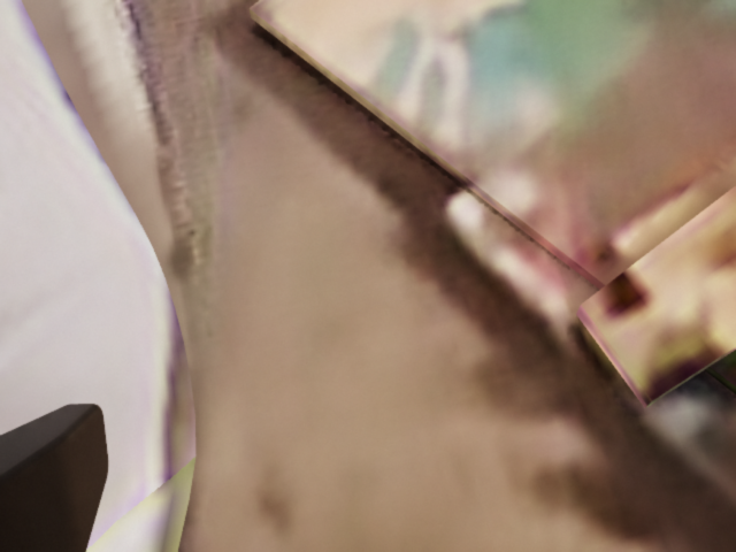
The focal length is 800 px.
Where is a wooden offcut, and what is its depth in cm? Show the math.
Position in the image: (677, 314)
Opposite edges: (653, 249), (731, 351)
Size in pixels = sqrt((731 - 653)**2 + (351 - 249)**2) = 128 px
Real size ~ 5.7 cm
Depth = focal length * real size / size in pixels = 800 * 5.7 / 128 = 35.6 cm
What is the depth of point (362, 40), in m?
0.459
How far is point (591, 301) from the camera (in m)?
0.366
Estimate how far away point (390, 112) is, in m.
0.437
